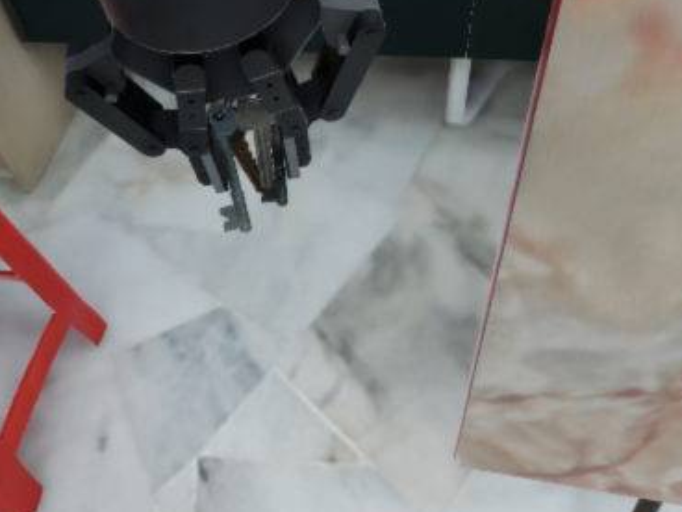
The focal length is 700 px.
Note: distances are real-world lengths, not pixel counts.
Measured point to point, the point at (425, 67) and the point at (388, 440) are 2.7 feet apart.
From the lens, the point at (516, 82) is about 4.8 feet away.
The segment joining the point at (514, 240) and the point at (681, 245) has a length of 0.3 feet.
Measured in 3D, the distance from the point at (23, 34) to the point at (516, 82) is 3.2 feet.
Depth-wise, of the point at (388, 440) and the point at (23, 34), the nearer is the point at (388, 440).
